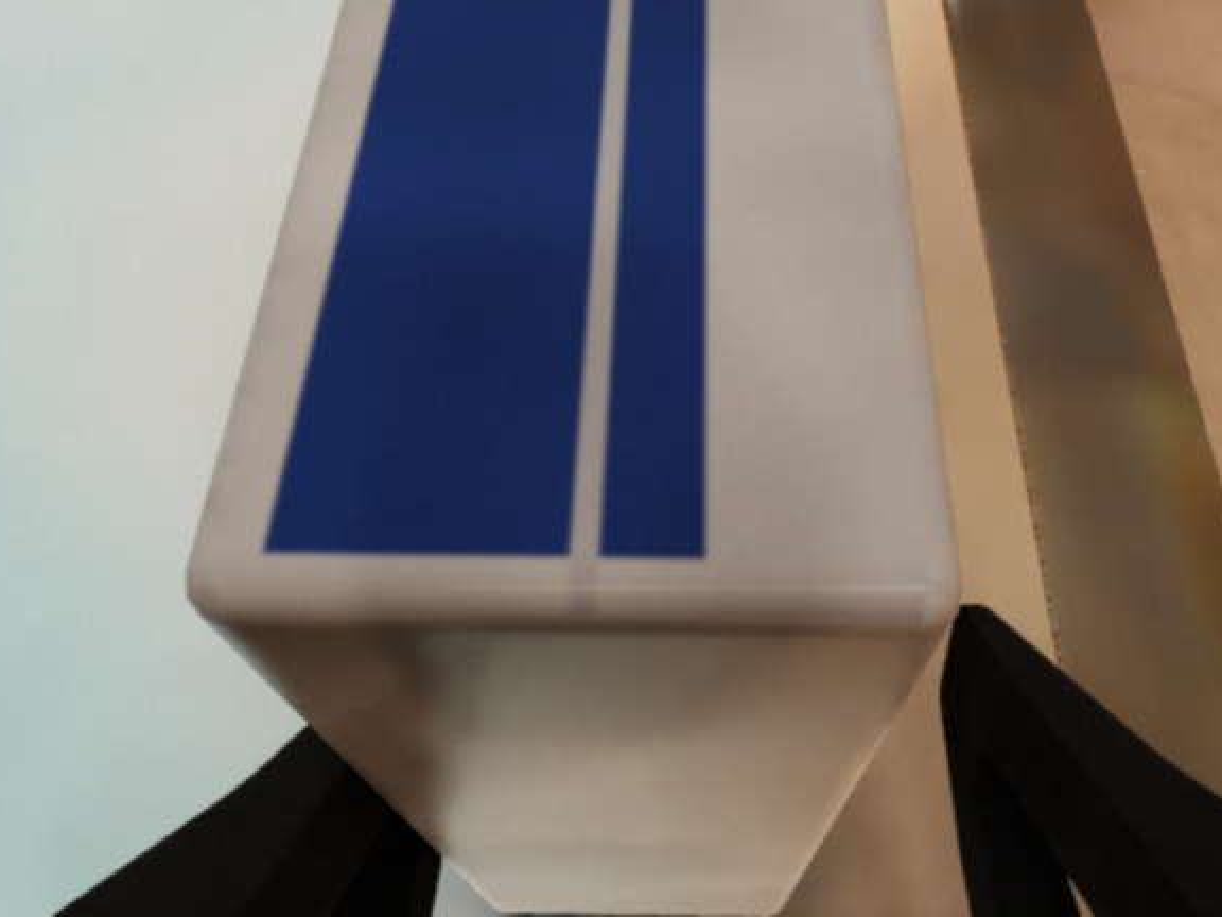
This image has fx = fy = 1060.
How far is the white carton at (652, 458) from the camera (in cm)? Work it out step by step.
Real size: about 3.8 cm
Opposite edges: (216, 458), (945, 458)
Apparent size = 945 - 216 = 729 px
Depth = focal length * real size / apparent size = 1060 * 3.8 / 729 = 5.5 cm
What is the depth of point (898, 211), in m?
0.064
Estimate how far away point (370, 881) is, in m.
0.100
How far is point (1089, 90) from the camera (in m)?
0.222
